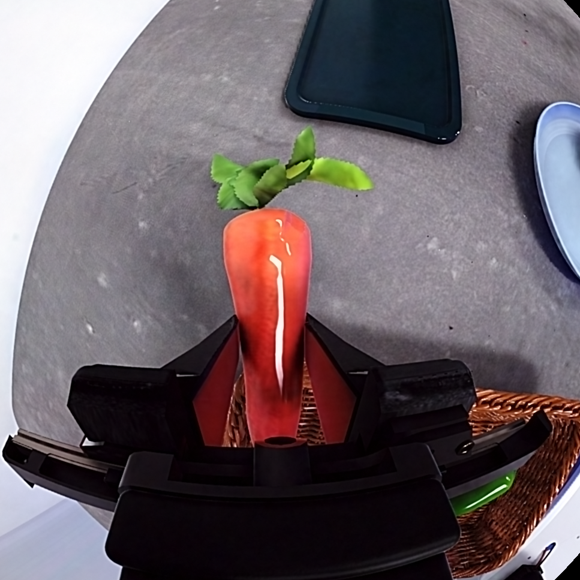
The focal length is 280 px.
the spot at pixel x=242, y=38/the dark teal tray at x=384, y=47 closer to camera: The dark teal tray at x=384, y=47
3D distance between the carrot at x=273, y=377 and the dark teal tray at x=384, y=47: 307 mm
the spot at pixel x=284, y=75 distance from viewpoint: 224 mm
depth to the carrot at x=273, y=377: 118 mm
depth of the spot at pixel x=467, y=233: 197 mm
less depth (the spot at pixel x=538, y=310 vs the spot at pixel x=319, y=167): The spot at pixel x=319, y=167
the spot at pixel x=538, y=310 ↔ the spot at pixel x=242, y=38 distance: 412 mm
